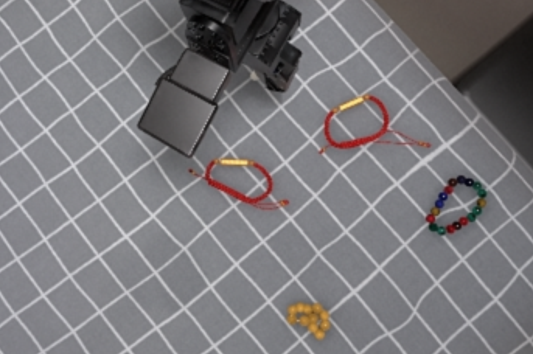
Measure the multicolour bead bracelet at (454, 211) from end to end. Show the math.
True size ≈ 7.0 cm
Edges: (441, 235), (473, 180)
Size in the image = √((473 − 441)² + (235 − 180)²) = 64 px
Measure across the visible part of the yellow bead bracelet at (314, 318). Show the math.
True size ≈ 4.7 cm
Edges: (289, 305), (329, 327)
Size in the image = √((329 − 289)² + (327 − 305)²) = 46 px
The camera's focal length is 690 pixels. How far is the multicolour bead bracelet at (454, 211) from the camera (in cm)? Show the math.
Depth = focal length × true size / size in the image = 690 × 7.0 / 64 = 75.5 cm
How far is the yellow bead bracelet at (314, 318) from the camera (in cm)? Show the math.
Depth = focal length × true size / size in the image = 690 × 4.7 / 46 = 70.5 cm
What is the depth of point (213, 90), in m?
0.52
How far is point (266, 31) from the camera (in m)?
0.55
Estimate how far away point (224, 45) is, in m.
0.48
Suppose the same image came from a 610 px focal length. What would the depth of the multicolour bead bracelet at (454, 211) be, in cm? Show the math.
Depth = focal length × true size / size in the image = 610 × 7.0 / 64 = 66.7 cm
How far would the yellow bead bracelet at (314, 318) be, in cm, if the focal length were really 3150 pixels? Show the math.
Depth = focal length × true size / size in the image = 3150 × 4.7 / 46 = 321.8 cm
